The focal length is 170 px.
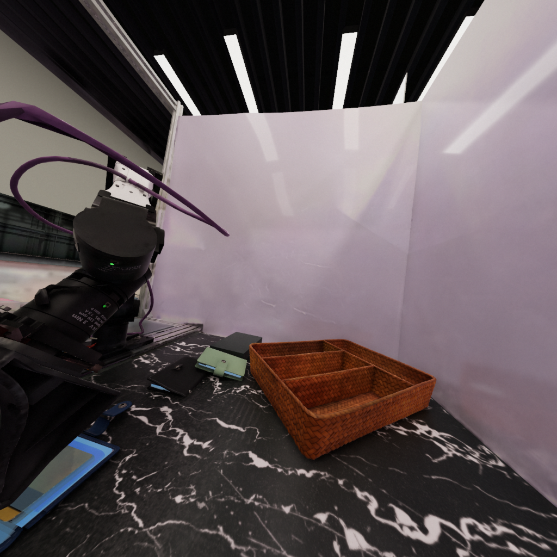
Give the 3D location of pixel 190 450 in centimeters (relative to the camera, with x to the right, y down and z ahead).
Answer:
(-10.9, 21.3, 21.4)

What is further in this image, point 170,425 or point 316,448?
point 170,425

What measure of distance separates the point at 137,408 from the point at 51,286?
220 mm

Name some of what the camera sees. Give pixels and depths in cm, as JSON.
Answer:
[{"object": "brown woven divided tray", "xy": [335, 377], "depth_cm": 33.4}, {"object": "green card holder", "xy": [224, 365], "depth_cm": 37.7}]

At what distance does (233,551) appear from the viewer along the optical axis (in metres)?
0.139

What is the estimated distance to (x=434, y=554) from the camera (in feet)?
0.501

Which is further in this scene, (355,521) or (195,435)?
(195,435)

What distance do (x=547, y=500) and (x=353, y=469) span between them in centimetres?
23.6

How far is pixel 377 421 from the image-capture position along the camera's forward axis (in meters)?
0.277

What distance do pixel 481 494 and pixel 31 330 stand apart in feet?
1.600

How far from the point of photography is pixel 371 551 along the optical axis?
149 millimetres

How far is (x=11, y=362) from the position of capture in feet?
0.365

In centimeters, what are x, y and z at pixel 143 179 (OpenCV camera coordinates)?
(-26.4, -19.3, 33.7)

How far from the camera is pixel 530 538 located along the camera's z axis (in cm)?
17.3

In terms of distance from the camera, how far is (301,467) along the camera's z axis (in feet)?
0.692

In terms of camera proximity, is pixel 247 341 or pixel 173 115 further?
pixel 173 115

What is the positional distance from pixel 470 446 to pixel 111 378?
2.074 feet

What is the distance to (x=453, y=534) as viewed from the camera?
0.167 m
